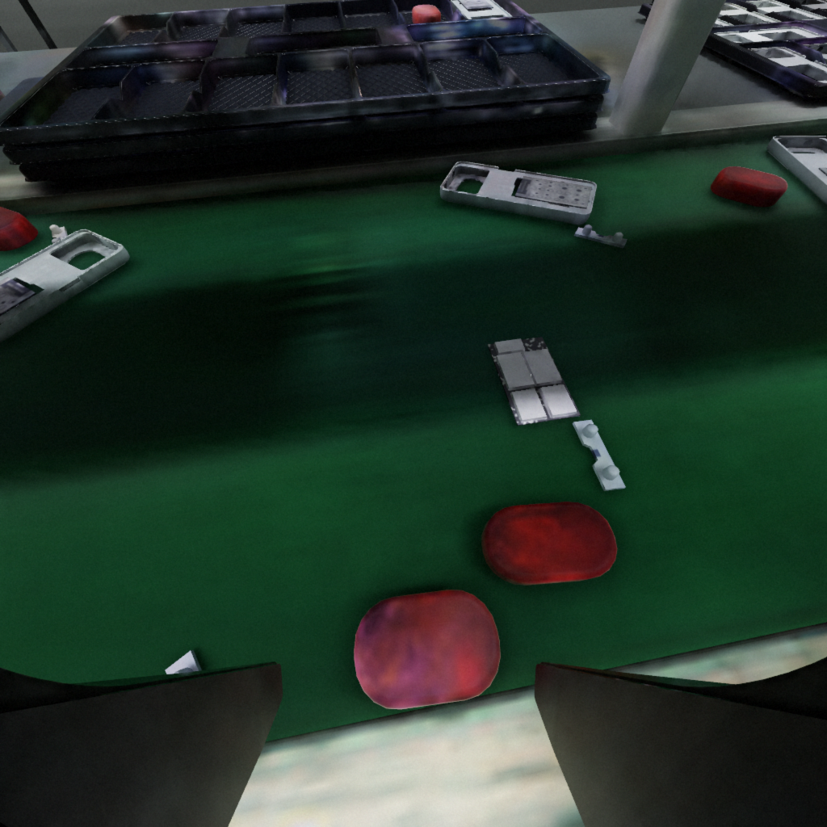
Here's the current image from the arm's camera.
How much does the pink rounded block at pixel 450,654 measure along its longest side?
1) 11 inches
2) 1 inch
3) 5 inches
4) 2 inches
4) 2 inches
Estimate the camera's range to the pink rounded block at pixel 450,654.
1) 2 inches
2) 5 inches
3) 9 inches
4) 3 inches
2) 5 inches
